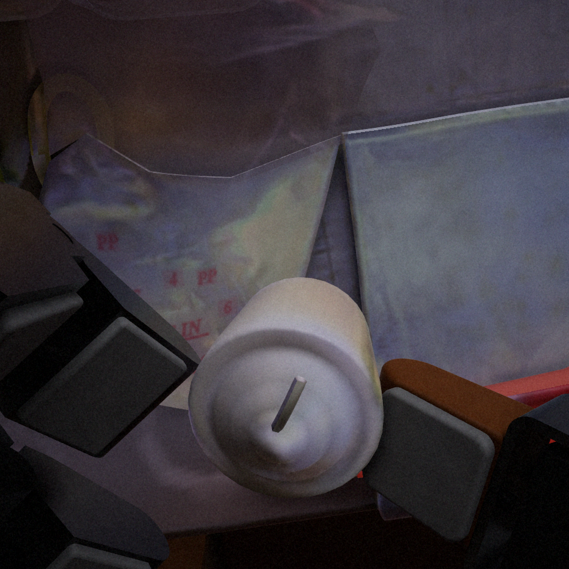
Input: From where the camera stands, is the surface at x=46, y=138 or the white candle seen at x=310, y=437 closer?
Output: the white candle seen at x=310, y=437
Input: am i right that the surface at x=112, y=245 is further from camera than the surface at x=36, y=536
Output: yes
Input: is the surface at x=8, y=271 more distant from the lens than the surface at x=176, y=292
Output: no
